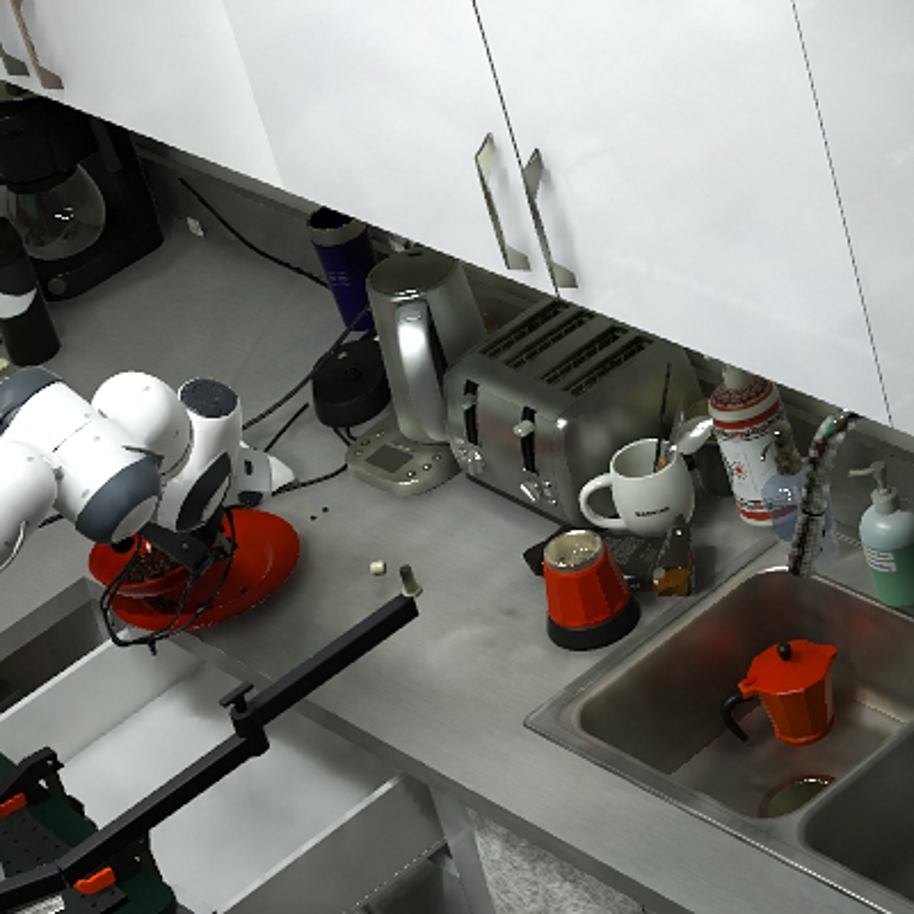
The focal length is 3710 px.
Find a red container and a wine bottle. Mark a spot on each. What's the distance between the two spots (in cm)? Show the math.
Red container: at (604, 620), depth ≈ 442.8 cm
Wine bottle: at (28, 334), depth ≈ 530.4 cm
Offset across the image ≈ 88.5 cm
Depth offset = 530.4 - 442.8 = 87.6 cm
Distance = √(offset across the image² + depth offset²) = √(88.5² + 87.6²) = 124.5 cm
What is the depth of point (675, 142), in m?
3.817
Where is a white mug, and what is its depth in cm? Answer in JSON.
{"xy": [647, 515], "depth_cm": 453.2}
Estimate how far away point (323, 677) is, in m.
3.646
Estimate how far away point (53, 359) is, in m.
5.338
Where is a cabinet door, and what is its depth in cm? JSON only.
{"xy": [672, 142], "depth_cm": 382.0}
